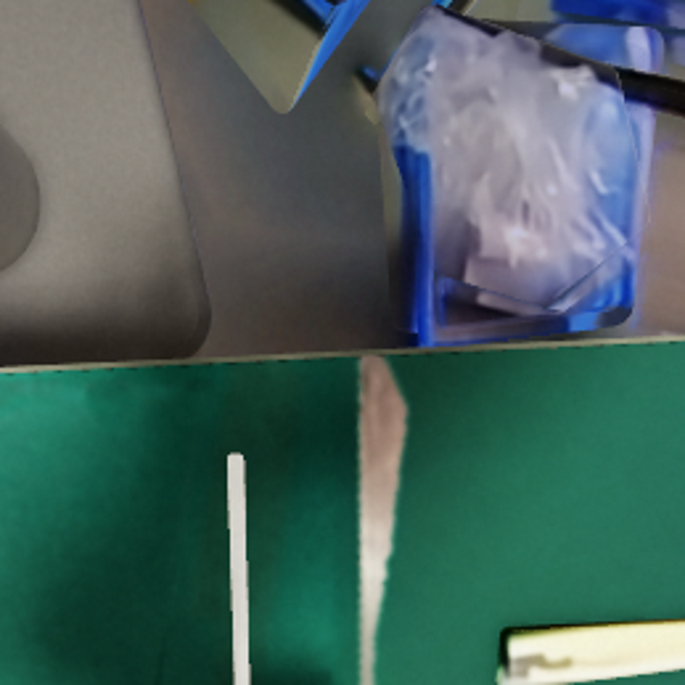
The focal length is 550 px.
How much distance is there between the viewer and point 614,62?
2.940 ft

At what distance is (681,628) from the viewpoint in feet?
0.76

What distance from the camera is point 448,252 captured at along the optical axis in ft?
2.50

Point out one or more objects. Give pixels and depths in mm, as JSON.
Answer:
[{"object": "blue crate", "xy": [493, 228], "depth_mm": 752}, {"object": "cream bar", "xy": [683, 641], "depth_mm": 231}]

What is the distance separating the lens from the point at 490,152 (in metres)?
0.75

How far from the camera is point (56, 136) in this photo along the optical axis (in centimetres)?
62.1

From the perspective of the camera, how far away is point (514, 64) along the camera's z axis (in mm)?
765

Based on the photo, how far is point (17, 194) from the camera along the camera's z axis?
0.54 meters
